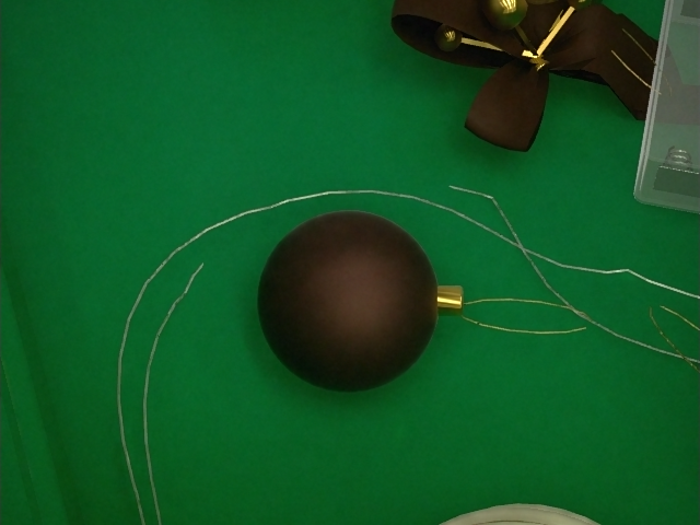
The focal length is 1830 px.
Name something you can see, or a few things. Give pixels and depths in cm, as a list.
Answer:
- brown ball ornament (354, 305): 38.1 cm

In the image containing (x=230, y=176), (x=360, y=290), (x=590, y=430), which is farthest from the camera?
(x=230, y=176)

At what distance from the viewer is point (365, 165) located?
1.450 ft

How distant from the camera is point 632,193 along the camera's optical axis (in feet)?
1.438

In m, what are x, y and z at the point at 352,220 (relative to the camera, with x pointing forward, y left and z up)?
(0.391, -0.001, 0.009)

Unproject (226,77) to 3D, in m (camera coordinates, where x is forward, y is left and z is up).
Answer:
(0.455, 0.031, 0.046)

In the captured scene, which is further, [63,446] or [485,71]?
[485,71]

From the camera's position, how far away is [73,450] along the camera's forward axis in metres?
0.404

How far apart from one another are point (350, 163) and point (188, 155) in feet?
0.129

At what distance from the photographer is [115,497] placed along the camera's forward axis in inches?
15.70

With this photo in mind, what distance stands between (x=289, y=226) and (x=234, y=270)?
0.057 ft

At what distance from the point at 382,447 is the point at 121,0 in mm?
140

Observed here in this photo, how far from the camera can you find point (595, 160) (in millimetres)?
443

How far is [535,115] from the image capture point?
42.7 centimetres

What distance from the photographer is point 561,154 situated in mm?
444

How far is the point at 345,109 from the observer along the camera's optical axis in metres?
0.450

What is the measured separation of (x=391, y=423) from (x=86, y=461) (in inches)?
2.66

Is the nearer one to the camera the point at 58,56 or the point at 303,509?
the point at 303,509
